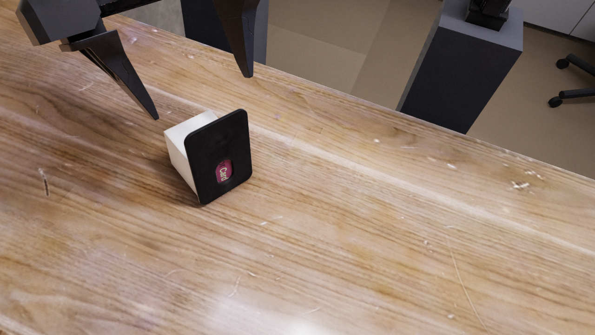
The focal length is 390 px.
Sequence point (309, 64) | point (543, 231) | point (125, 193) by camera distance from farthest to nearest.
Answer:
point (309, 64) → point (543, 231) → point (125, 193)

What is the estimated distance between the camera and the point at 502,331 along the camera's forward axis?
0.35m

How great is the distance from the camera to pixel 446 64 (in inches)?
27.19

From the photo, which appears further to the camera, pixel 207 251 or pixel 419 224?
pixel 419 224

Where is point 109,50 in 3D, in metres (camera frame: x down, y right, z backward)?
(-0.076, -0.123, -0.253)

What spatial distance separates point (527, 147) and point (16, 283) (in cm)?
190.0

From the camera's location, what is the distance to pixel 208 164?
0.36 meters

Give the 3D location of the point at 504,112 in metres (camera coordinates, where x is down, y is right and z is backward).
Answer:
(-0.264, 0.994, -1.852)

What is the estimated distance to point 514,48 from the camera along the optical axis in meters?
0.63

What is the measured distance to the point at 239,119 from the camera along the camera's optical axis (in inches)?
13.76

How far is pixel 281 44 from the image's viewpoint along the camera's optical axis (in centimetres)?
197.6

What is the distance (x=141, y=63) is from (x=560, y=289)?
0.55m

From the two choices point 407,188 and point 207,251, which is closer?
point 207,251

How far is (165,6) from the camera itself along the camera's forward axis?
145.9 centimetres

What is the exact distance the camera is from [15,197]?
1.233 ft

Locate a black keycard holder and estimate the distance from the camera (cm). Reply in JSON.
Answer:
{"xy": [201, 151], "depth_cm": 34.1}

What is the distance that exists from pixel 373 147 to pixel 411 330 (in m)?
0.21

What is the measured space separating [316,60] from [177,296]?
173.1 cm
